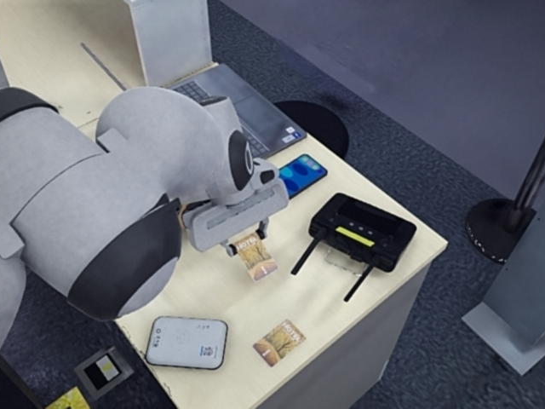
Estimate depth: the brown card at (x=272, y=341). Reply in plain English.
It's about 949 mm away.
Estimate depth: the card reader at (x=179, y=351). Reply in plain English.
It's about 914 mm away.
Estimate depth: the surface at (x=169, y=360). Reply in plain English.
It's about 903 mm away.
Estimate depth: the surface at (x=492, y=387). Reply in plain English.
It's about 1650 mm away.
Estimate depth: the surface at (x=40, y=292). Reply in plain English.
It's about 1836 mm away.
